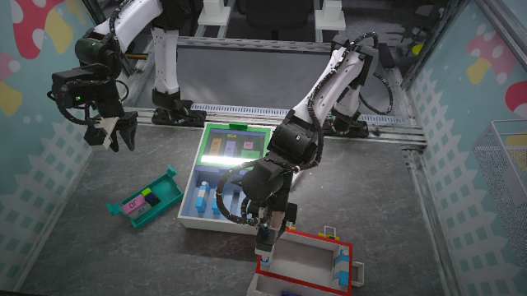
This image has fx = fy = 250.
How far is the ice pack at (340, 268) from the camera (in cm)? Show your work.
Real span ≈ 8.0 cm
Opposite edges: (340, 285), (342, 250)
Span in the image = √((342 − 340)² + (285 − 250)²) = 35 px
Distance from the camera = focal length × real span ÷ span in the image = 250 × 8.0 ÷ 35 = 57.1 cm
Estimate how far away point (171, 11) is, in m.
0.693
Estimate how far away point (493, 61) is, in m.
0.655
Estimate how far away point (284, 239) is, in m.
0.717
